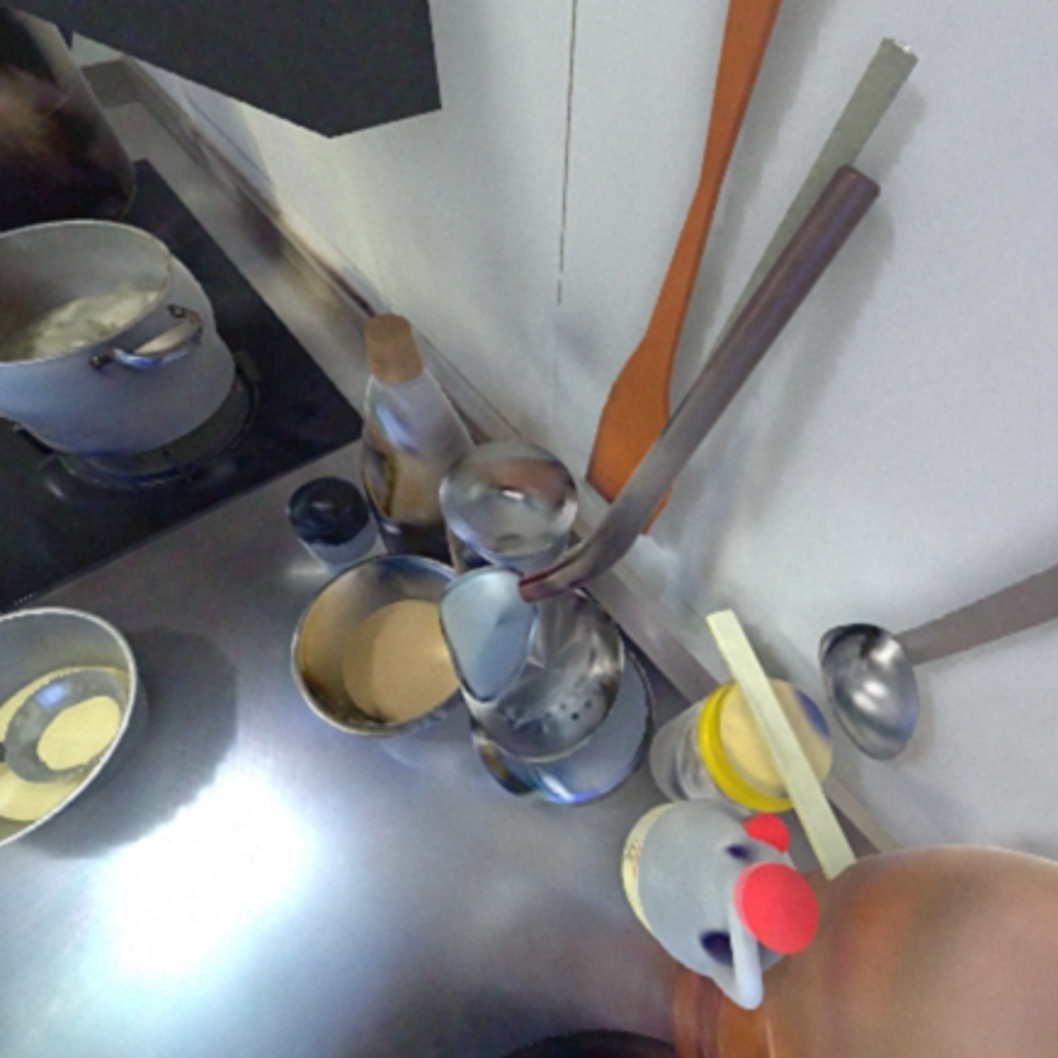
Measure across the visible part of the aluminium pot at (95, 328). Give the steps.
Actual size ≈ 22.7 cm
Opposite edges: (57, 448), (68, 221)
Size in pixels = √((68 - 57)² + (448 - 221)²) = 227 px
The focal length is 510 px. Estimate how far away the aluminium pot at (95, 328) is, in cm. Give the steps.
Distance = focal length × actual size / size in pixels = 510 × 22.7 / 227 = 51.0 cm
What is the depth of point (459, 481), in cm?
36.6
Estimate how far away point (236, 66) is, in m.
0.246
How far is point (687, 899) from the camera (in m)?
0.269
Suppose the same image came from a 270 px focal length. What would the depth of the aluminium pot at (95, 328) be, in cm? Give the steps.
Distance = focal length × actual size / size in pixels = 270 × 22.7 / 227 = 27.0 cm
